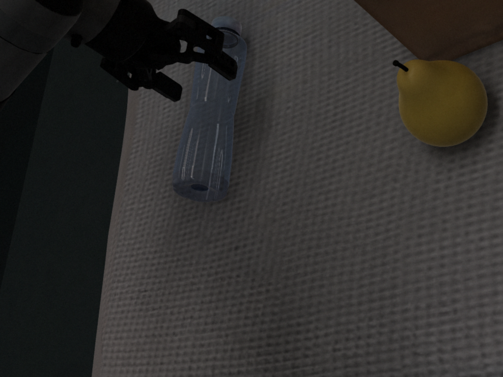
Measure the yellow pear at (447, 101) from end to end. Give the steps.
Real span ≈ 7.4 cm
Endpoints: (398, 103), (487, 101)
Apparent span = √((487 - 398)² + (103 - 101)²) = 89 px
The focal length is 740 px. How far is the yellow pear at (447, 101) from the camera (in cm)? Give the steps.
Distance from the camera = focal length · real span / apparent span = 740 · 7.4 / 89 = 61.5 cm
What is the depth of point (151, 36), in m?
0.770
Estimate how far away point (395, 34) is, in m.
0.673
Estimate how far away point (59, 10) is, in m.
0.606
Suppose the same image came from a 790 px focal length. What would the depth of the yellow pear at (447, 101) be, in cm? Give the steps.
Distance from the camera = focal length · real span / apparent span = 790 · 7.4 / 89 = 65.7 cm
